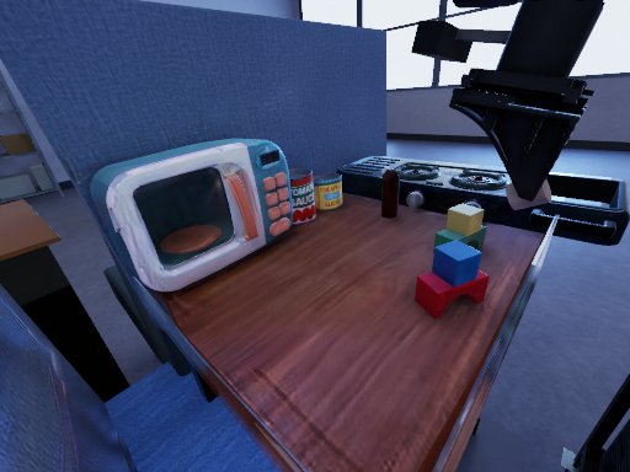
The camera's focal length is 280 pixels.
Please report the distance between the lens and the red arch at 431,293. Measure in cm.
26.8 cm
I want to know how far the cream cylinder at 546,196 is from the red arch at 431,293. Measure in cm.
14.4 cm
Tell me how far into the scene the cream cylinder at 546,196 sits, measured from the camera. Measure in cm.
27.0 cm
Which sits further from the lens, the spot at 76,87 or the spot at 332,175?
the spot at 332,175
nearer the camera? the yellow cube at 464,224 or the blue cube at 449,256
the blue cube
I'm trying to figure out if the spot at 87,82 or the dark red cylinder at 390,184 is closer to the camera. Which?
the spot at 87,82
